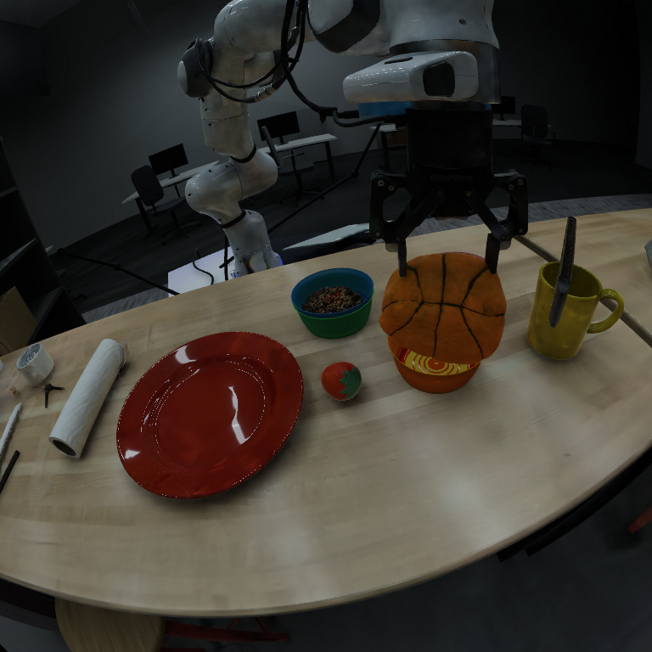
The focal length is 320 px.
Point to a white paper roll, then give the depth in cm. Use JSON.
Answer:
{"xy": [109, 364], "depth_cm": 44.3}

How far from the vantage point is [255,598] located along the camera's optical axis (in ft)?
0.685

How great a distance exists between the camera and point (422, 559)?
0.713 feet

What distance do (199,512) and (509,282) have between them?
1.845 ft

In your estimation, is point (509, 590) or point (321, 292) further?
point (509, 590)

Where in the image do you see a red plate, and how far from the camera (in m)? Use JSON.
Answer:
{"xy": [213, 406], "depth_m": 0.387}

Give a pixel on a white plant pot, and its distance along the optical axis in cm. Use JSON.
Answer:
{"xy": [39, 366], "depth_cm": 48.2}

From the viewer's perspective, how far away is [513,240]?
1.989ft

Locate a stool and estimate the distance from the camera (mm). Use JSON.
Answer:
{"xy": [139, 625], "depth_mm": 367}

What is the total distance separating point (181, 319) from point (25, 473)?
41.0 centimetres

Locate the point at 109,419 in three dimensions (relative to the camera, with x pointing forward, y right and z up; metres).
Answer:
(0.398, -0.325, -0.141)

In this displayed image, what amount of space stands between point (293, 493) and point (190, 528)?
0.116 metres

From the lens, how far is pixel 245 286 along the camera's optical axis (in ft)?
2.052

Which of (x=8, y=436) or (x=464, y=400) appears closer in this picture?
(x=464, y=400)

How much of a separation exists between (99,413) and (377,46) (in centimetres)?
58.9

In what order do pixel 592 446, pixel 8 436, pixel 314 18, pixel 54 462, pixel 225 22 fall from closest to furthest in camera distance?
pixel 314 18 → pixel 592 446 → pixel 225 22 → pixel 54 462 → pixel 8 436

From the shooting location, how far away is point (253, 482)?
305 mm

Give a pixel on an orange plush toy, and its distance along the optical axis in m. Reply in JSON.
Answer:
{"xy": [461, 298], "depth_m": 0.282}

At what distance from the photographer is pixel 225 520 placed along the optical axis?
10.73 inches

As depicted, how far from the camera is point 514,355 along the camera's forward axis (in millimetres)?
371

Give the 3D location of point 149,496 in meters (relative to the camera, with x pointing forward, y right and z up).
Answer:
(0.299, -0.202, -0.194)

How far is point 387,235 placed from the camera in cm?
28.5
